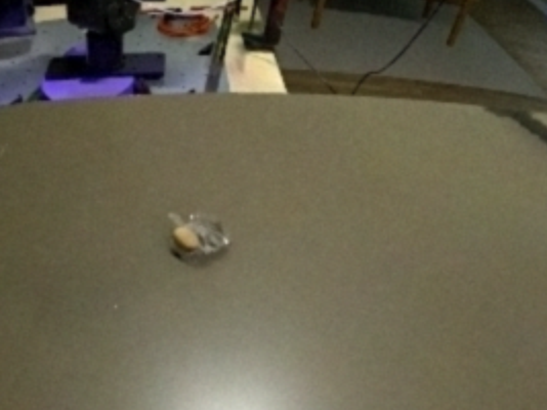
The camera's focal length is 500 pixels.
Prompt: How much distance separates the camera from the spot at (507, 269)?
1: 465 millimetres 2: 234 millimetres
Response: 1

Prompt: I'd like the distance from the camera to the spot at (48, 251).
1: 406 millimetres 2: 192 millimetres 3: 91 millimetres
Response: 1

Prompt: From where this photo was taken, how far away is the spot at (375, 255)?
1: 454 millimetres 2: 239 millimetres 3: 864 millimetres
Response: 1

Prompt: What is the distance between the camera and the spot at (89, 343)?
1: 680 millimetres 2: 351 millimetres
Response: 2

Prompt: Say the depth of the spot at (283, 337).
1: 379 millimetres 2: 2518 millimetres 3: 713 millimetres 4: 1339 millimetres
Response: 1

